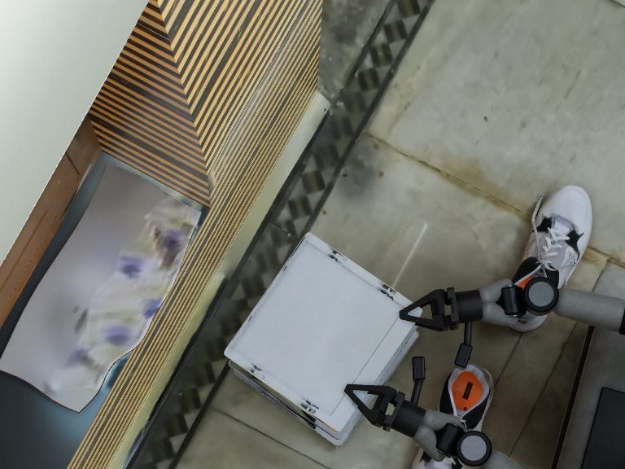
Question: Say whether the floral cloth seen at (x=118, y=278) is located less than 30 feet from the camera that shot this.
[a] No
[b] Yes
Answer: [b]

Question: Say whether the point at (x=449, y=19) is located less than 8 feet from the camera that shot this.
[a] Yes
[b] No
Answer: [b]

Question: Say whether the white rectangular stand seen at (x=294, y=330) is located less than 30 feet from the camera that shot this.
[a] No
[b] Yes
Answer: [b]

